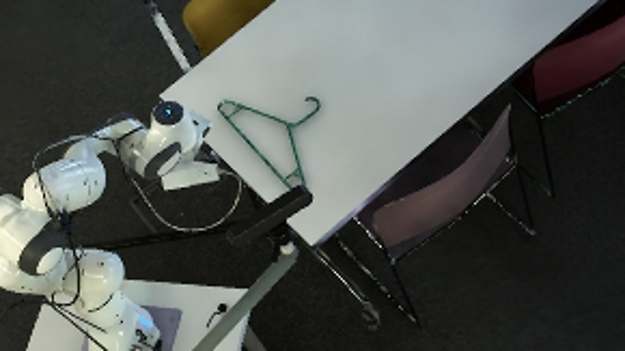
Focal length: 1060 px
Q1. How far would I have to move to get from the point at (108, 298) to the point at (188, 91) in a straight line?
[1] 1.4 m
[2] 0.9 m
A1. 2

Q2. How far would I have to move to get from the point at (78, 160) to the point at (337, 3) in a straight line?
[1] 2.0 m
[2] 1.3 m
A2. 2

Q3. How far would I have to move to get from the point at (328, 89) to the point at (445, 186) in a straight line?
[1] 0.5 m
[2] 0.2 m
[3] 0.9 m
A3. 1

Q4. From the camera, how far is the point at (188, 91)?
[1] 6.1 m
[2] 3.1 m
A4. 2

